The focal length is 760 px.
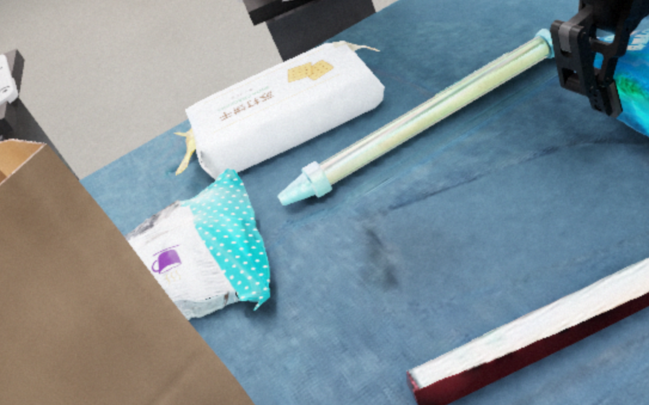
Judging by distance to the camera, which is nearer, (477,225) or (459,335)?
(459,335)

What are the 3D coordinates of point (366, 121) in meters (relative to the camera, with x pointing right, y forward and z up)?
(0.042, 0.746, 0.080)

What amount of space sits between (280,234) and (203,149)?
0.123 meters

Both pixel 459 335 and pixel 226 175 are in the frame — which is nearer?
pixel 459 335

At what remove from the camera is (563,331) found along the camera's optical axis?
480 millimetres

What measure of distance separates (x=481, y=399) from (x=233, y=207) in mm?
287

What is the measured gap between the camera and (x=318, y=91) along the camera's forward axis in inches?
28.70

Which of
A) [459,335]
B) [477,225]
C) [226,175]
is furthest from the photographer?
[226,175]

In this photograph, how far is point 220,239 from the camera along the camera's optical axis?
63.8cm

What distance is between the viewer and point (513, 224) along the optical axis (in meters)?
0.583

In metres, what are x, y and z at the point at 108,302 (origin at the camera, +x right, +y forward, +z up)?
(-0.110, 0.403, -0.051)

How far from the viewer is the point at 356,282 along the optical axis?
597 mm

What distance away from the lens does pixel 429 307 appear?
555mm

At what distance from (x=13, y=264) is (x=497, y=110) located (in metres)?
0.457

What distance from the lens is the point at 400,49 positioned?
819 millimetres

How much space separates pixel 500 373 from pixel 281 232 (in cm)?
25.0

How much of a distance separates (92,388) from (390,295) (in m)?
0.238

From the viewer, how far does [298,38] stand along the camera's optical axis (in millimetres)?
996

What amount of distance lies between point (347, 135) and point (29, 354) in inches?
16.42

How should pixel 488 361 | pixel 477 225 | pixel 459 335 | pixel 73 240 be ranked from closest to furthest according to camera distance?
1. pixel 73 240
2. pixel 488 361
3. pixel 459 335
4. pixel 477 225

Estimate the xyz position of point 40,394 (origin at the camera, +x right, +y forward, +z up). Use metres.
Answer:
(-0.139, 0.391, -0.094)

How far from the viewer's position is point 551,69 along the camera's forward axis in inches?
27.72

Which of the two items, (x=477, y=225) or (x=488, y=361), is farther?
(x=477, y=225)
